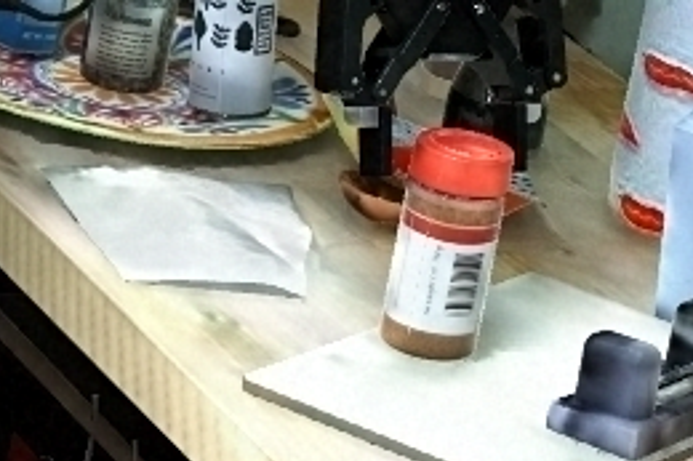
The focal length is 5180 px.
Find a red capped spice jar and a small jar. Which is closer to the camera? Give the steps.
Red capped spice jar: pixel (417, 291), depth ~ 277.9 cm
Small jar: pixel (131, 70), depth ~ 311.7 cm
Compare the depths: 277.9 < 311.7
Answer: red capped spice jar
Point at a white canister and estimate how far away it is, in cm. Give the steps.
Location: (241, 67)
Edges: (192, 56), (274, 61)
Span in pixels = sqrt((274 - 192)**2 + (61 - 56)**2) = 82 px
Actual span ~ 4.9 cm
Distance = focal length * actual span / span in pixels = 5180 * 4.9 / 82 = 309.5 cm
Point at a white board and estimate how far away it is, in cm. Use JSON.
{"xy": [483, 417], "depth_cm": 273.3}
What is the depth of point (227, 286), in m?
2.863
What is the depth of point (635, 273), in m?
3.022
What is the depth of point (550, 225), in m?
3.073
